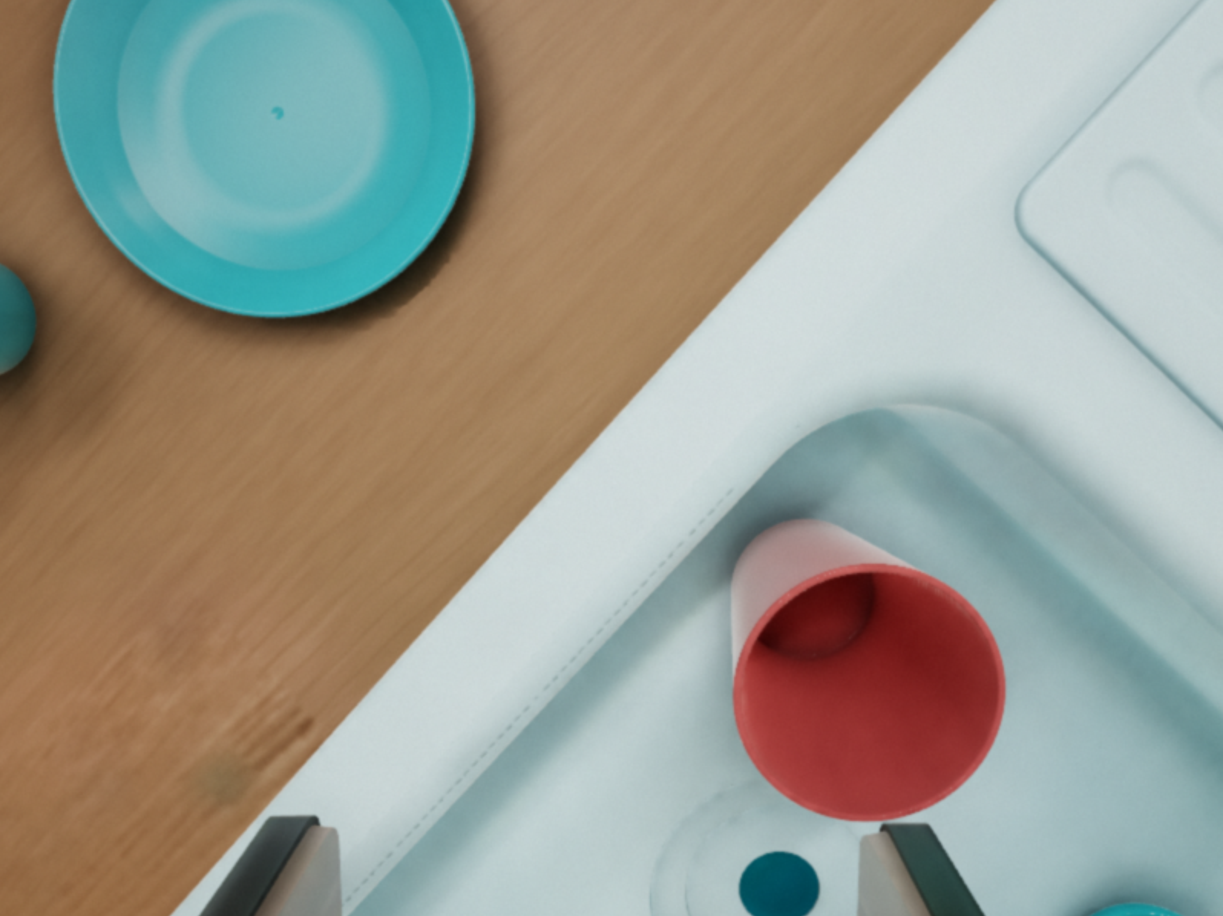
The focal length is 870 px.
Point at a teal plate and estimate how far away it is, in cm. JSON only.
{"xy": [299, 103], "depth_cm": 21.2}
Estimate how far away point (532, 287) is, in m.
0.220
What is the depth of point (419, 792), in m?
0.130
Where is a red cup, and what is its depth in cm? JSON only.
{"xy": [862, 625], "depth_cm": 18.5}
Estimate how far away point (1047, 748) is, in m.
0.191
